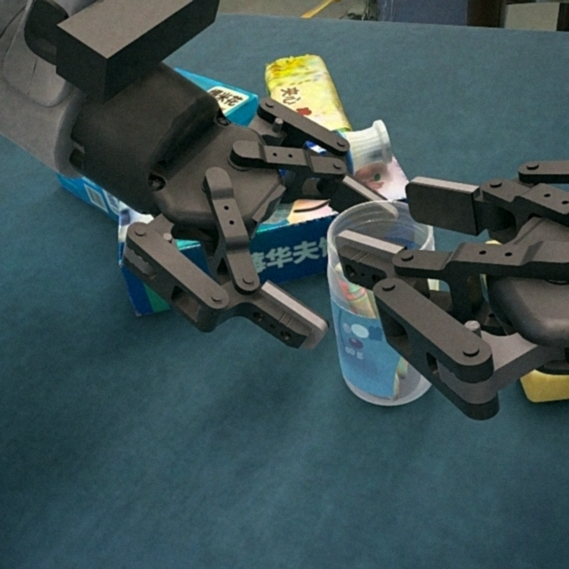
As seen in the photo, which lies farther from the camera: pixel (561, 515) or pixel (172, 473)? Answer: pixel (172, 473)
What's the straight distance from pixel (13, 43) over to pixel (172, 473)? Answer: 24 centimeters
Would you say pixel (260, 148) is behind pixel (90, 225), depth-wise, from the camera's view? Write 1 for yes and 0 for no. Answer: 0
